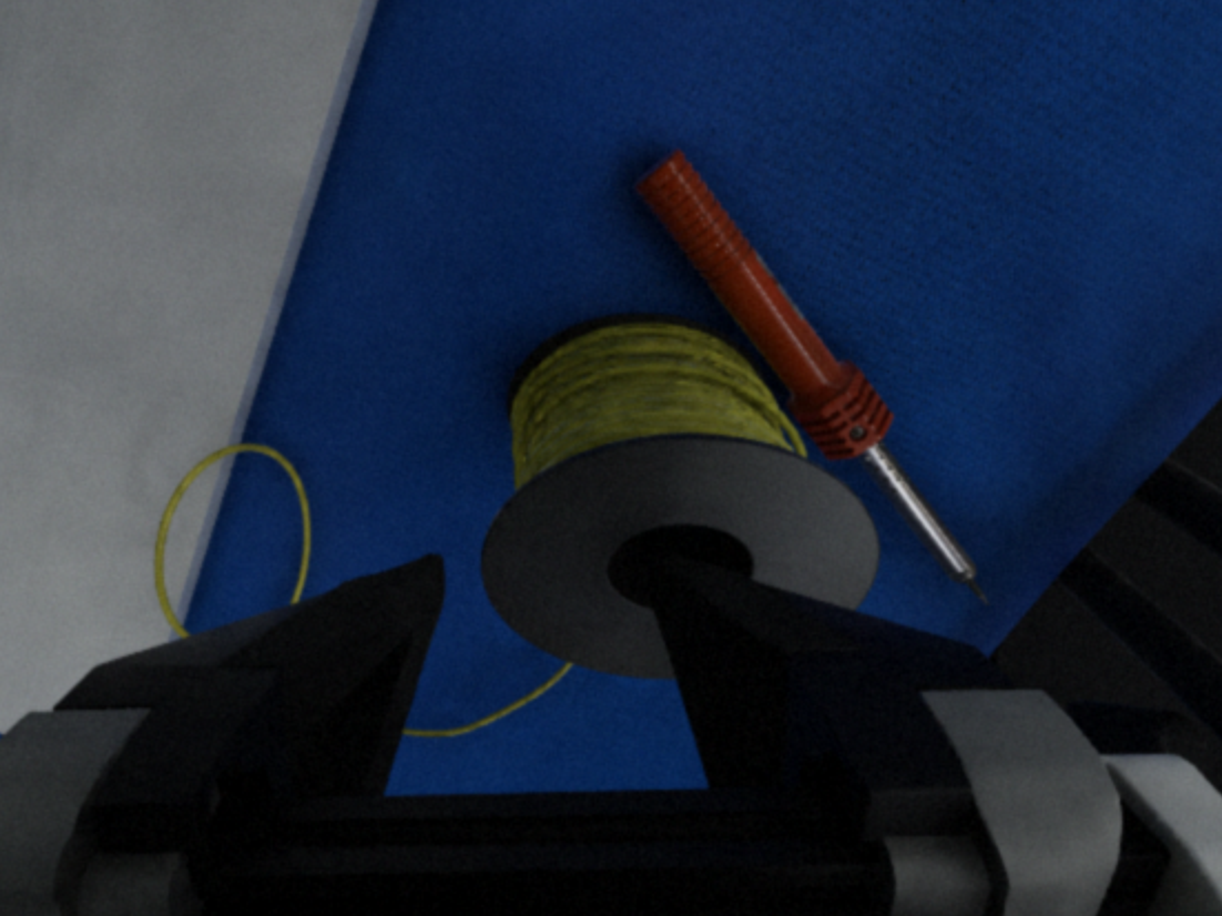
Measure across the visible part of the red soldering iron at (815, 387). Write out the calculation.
Physical size ≈ 2.4 cm
Edges: (789, 407), (851, 361)
Apparent size = √((851 − 789)² + (407 − 361)²) = 77 px
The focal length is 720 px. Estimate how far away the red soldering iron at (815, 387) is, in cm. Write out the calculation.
Distance from the camera = focal length × physical size ÷ apparent size = 720 × 2.4 ÷ 77 = 22.4 cm
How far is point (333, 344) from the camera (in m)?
0.24
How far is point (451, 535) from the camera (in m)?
0.28
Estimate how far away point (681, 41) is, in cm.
20.5
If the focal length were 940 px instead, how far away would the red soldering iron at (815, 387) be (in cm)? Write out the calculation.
Distance from the camera = focal length × physical size ÷ apparent size = 940 × 2.4 ÷ 77 = 29.3 cm
